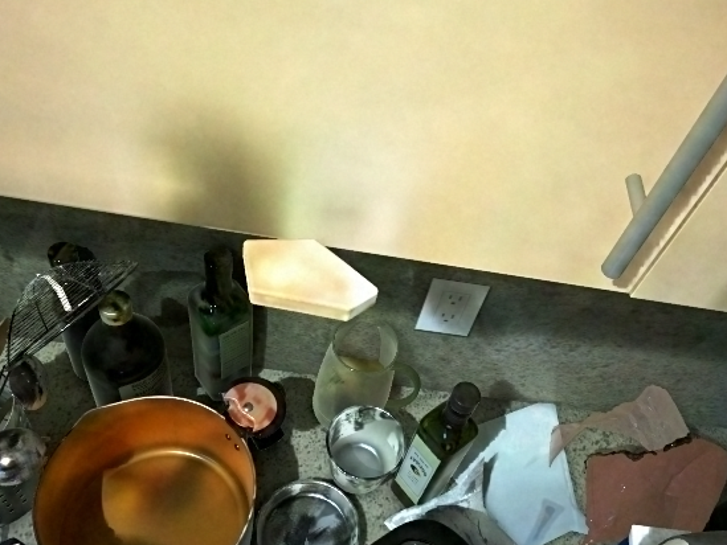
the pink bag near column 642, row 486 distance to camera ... 878 millimeters
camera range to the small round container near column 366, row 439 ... 963 millimeters
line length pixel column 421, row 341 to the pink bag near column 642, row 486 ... 339 millimeters
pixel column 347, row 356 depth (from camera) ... 983 millimeters
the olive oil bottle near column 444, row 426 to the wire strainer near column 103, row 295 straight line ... 374 millimeters
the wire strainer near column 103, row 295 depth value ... 646 millimeters
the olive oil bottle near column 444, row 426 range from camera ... 766 millimeters
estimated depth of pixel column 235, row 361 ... 921 millimeters
